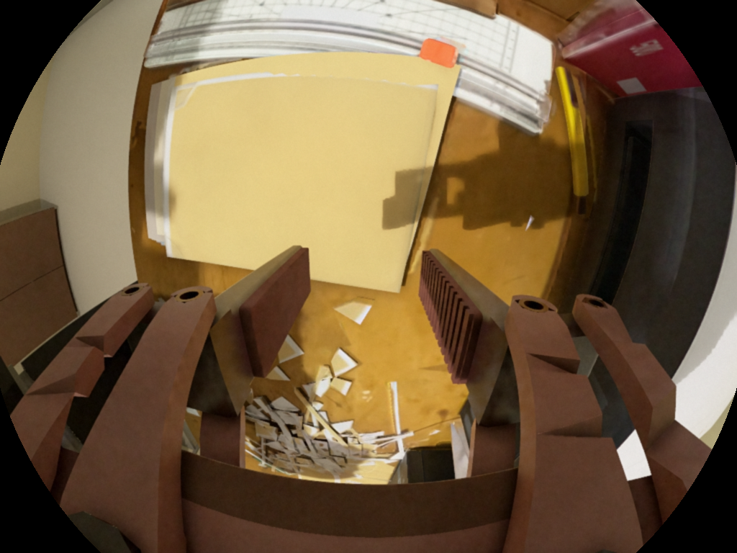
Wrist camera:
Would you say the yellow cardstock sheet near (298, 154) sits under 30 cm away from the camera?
Yes
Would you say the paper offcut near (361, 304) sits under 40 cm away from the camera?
Yes
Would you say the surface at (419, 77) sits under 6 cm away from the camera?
No
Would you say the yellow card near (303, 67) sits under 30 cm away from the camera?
Yes
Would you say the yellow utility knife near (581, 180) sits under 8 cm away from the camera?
No
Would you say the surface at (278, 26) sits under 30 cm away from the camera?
Yes
